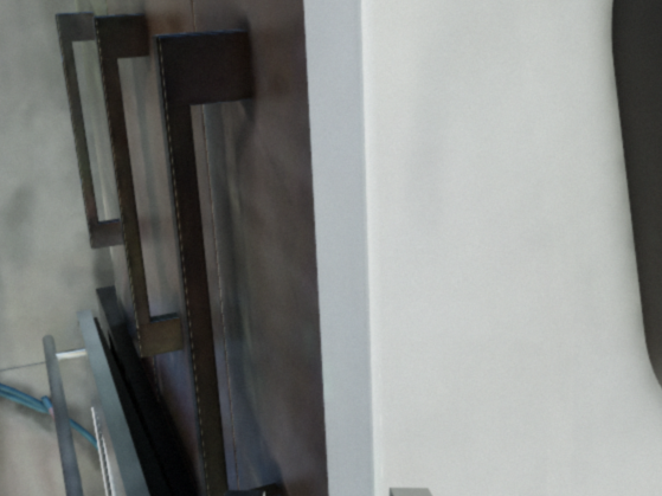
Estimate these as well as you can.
The spot at pixel 295,43 lies at a distance from the mini fridge door @ 124,459 of about 0.49m.
Of the two, the mini fridge door @ 124,459 and the spot at pixel 295,43, the farther is the mini fridge door @ 124,459.
The actual distance between the spot at pixel 438,131 and the spot at pixel 70,57 is close to 0.61m.
The Euclidean distance from the spot at pixel 304,153 to the spot at pixel 156,444 measures 0.49m.
The depth of the spot at pixel 438,131 is 0.20m.
The spot at pixel 84,278 and the spot at pixel 274,427 are 0.76m apart.
The spot at pixel 274,427 lies at roughly 0.35m from the camera.
The distance between the lens and the spot at pixel 156,444 is 0.69m.
